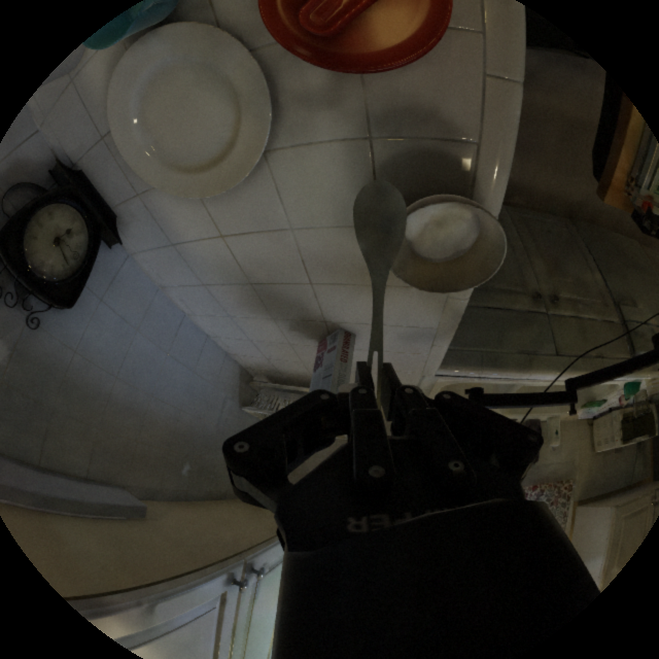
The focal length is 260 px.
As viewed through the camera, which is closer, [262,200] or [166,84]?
[166,84]

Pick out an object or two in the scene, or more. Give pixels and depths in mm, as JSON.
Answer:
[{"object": "cabinet door", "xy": [553, 254], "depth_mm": 736}, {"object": "bowl", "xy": [491, 241], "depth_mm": 226}, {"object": "spoon", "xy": [380, 233], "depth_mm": 152}, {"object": "black clock", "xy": [65, 228], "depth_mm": 225}, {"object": "white plate", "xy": [192, 106], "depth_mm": 167}]

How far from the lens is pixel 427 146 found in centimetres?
19.1

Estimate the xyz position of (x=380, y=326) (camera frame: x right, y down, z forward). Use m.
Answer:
(0.030, -0.002, 0.152)

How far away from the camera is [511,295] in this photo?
2.265 ft

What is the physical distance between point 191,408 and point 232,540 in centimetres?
36.2

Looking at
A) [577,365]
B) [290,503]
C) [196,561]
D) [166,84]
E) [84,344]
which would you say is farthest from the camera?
[577,365]

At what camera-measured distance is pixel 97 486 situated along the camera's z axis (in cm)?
29.0

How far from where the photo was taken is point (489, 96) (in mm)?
127

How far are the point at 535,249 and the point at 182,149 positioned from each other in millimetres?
1124

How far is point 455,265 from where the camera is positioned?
0.277 metres

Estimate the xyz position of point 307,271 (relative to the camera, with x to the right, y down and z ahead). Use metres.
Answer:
(-0.033, -0.088, 0.387)

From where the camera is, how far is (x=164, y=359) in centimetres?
52.7

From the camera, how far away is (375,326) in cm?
15.3

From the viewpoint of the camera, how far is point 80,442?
291 mm

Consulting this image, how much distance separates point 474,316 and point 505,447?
70.5 centimetres

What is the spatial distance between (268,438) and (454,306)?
383 mm

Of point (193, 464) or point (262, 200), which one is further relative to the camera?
point (193, 464)
